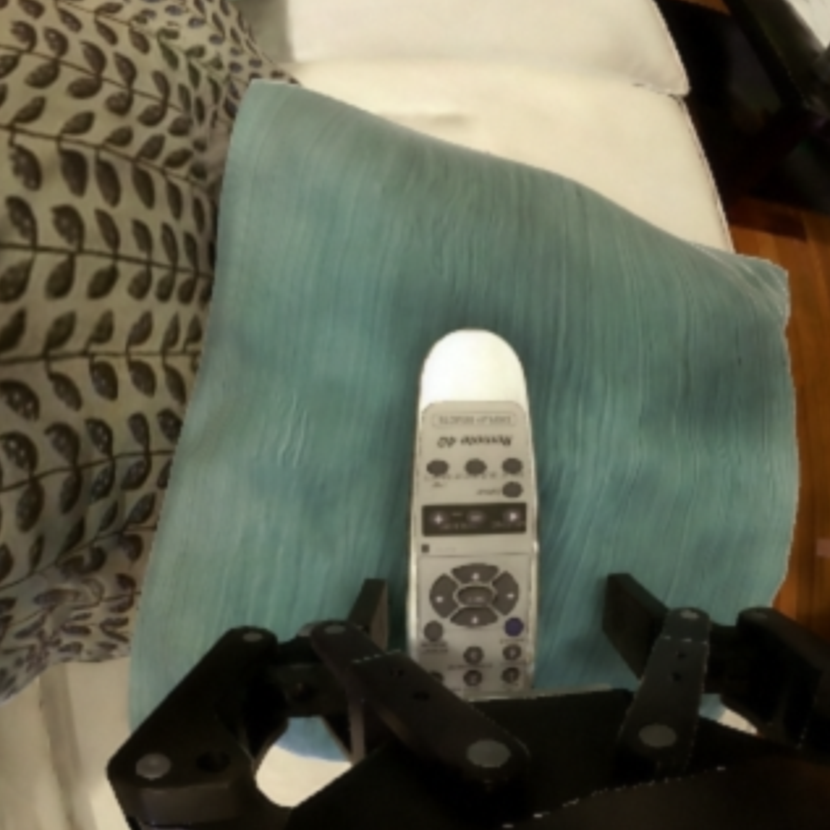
Which side would I find the surface at <535, 231> on relative to my fingers, left or right? Answer: right
For alignment with the surface at <205, 32>, what lateral step should the arm take? Use cm. Answer: left 15.9 cm
I'm aiming for the surface at <566, 242>: left or right from here? Answer: right
How much higher or lower than the tool line is the surface at <566, 242>, as seen by the wrist camera? Use cm. Answer: up 12.9 cm
The surface at <535, 231>: still ahead of the fingertips after they advance 1 cm in the direction they face? Answer: yes
